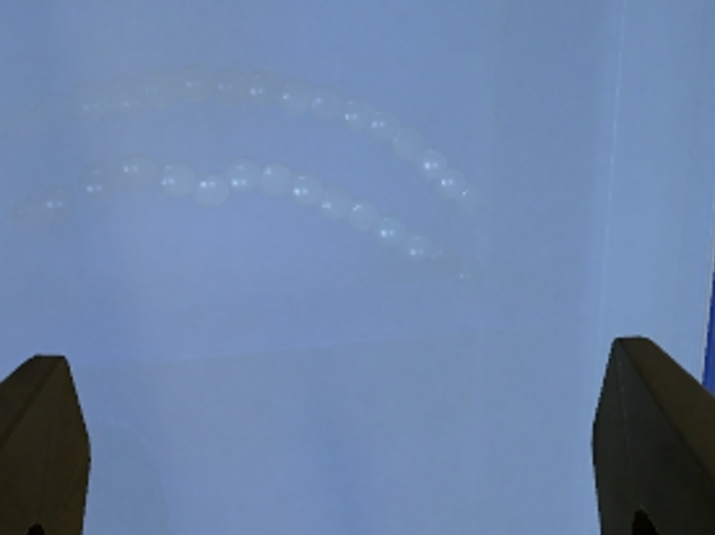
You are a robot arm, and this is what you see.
What depth would a depth sensor at the camera report for pixel 601,497?
9.2 centimetres

What distance separates pixel 622,424 from the camera?
8.5 centimetres

Tell me the distance from the viewpoint to pixel 617,406.
8.7 centimetres

What's the depth of pixel 630,403 in this frame?
8.3 centimetres

Give me the range from the camera to pixel 35,377.
8.5 centimetres

